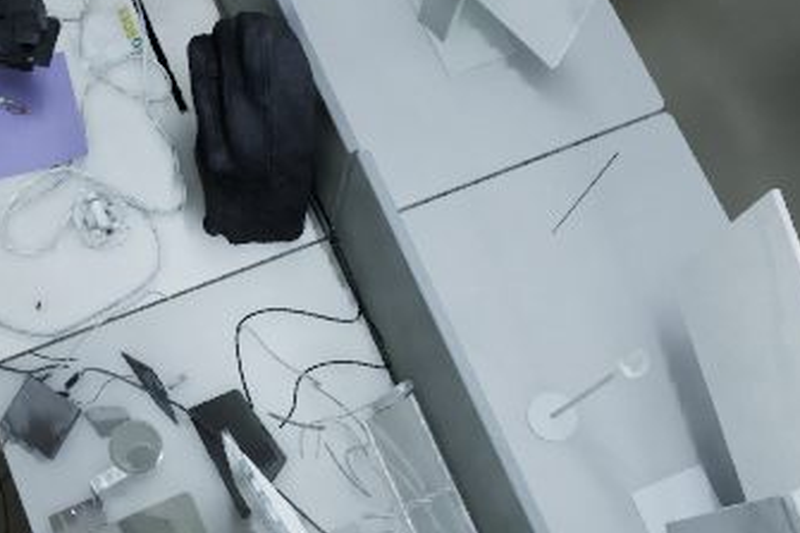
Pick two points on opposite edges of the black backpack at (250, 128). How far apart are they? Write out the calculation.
True size ≈ 21.7 cm
Edge pixels: (195, 132), (315, 124)
Size in pixels = √((315 − 195)² + (132 − 124)²) = 120 px
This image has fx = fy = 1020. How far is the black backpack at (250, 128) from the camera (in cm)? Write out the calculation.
Distance from the camera = focal length × true size ÷ size in pixels = 1020 × 21.7 ÷ 120 = 184.4 cm
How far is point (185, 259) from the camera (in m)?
2.077
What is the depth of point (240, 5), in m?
2.048
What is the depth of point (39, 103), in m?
2.145
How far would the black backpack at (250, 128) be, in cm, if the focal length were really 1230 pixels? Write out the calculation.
Distance from the camera = focal length × true size ÷ size in pixels = 1230 × 21.7 ÷ 120 = 222.4 cm
